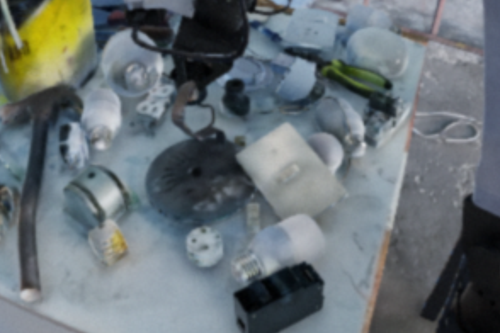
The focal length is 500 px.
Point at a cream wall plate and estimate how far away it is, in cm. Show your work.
Location: (276, 165)
Edge pixels: (263, 196), (317, 156)
Span in pixels = √((317 - 263)² + (196 - 156)²) = 67 px
Physical span ≈ 7.0 cm
Depth = focal length · physical span / span in pixels = 500 · 7.0 / 67 = 52.2 cm
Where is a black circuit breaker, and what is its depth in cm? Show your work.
Location: (267, 303)
Edge pixels: (236, 322), (321, 277)
Span in pixels = √((321 - 236)² + (322 - 277)²) = 96 px
Physical span ≈ 8.1 cm
Depth = focal length · physical span / span in pixels = 500 · 8.1 / 96 = 42.2 cm
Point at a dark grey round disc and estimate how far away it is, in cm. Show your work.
Location: (206, 174)
Edge pixels: (147, 195), (225, 136)
Span in pixels = √((225 - 147)² + (195 - 136)²) = 98 px
Physical span ≈ 11.0 cm
Depth = focal length · physical span / span in pixels = 500 · 11.0 / 98 = 56.1 cm
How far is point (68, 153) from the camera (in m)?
0.523
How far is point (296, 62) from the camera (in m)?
0.603
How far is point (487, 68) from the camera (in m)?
0.290
